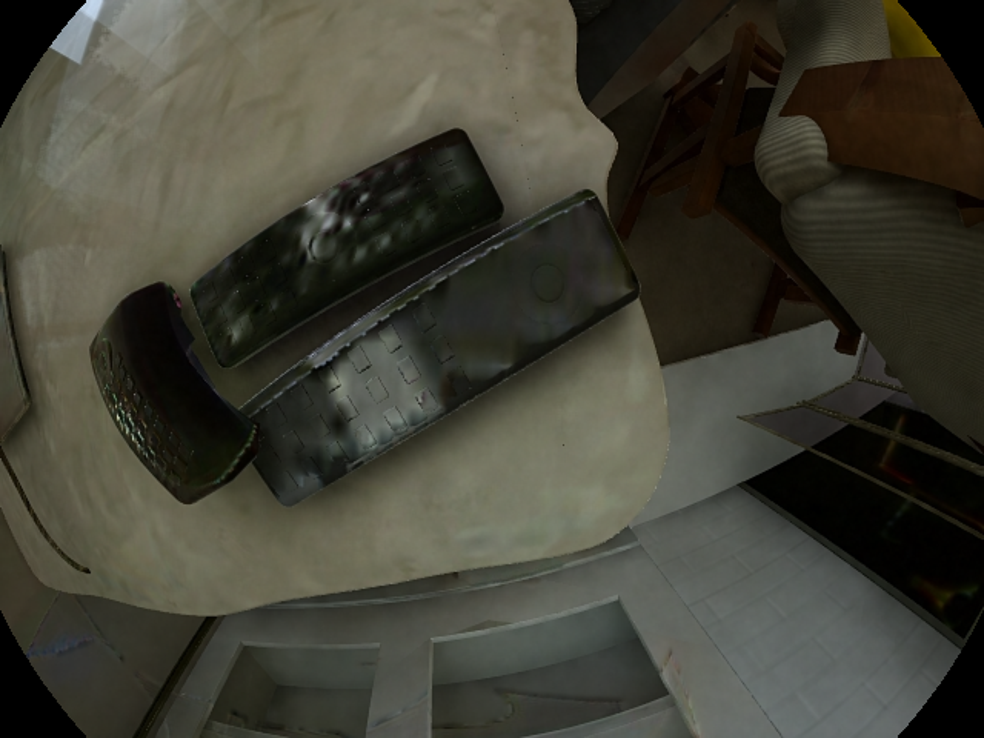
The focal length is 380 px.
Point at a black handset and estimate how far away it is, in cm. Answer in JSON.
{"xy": [171, 442], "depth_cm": 10.2}
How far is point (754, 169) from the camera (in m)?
0.41
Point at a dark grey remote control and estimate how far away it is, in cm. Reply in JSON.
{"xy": [351, 398], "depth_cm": 13.3}
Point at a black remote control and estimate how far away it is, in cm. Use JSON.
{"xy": [294, 274], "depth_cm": 12.9}
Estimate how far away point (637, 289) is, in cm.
13.7
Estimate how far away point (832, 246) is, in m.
0.23
